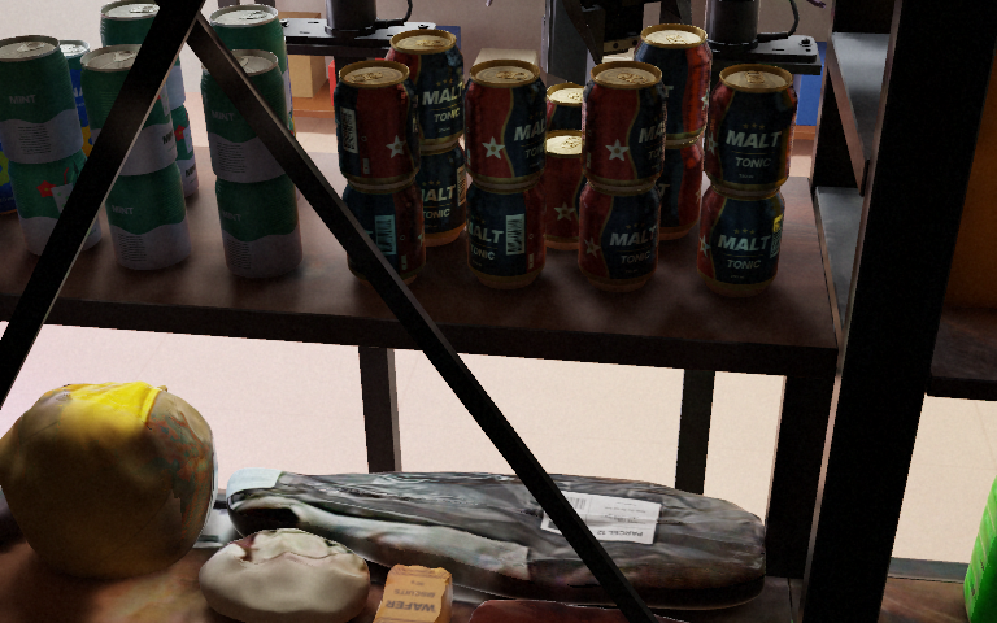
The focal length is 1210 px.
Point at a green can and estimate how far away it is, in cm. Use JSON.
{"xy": [243, 221], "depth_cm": 98.0}
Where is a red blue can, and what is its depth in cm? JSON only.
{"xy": [619, 222], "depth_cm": 94.3}
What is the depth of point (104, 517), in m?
1.336
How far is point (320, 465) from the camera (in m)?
2.415
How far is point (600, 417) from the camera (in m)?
2.543
